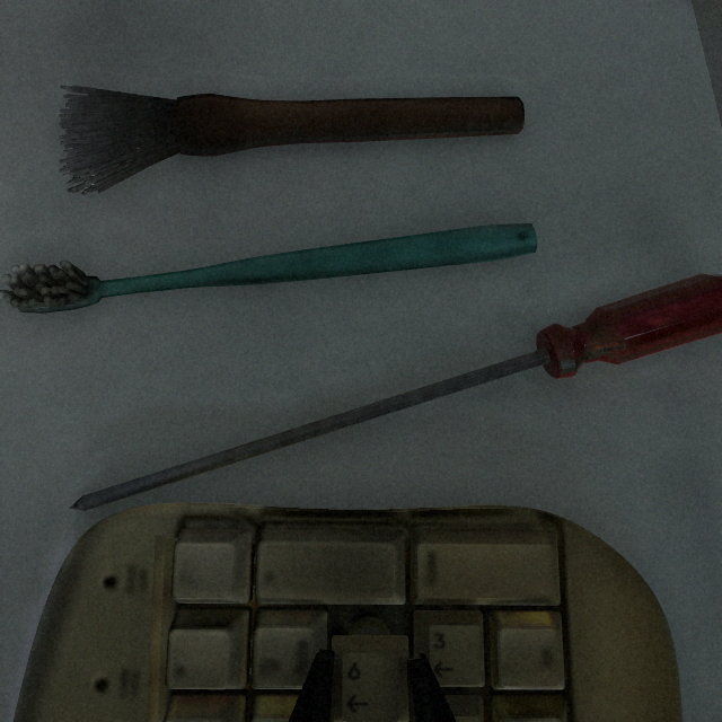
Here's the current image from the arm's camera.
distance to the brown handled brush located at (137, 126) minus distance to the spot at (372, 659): 0.064 meters
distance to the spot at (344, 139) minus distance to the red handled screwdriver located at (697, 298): 0.024 meters
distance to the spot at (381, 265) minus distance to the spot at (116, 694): 0.042 meters
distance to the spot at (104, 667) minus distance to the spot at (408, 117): -0.047 meters
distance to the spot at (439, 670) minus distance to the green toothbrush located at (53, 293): -0.036 meters
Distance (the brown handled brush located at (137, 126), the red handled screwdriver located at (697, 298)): 0.177 meters
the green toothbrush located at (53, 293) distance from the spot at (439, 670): 0.146 meters
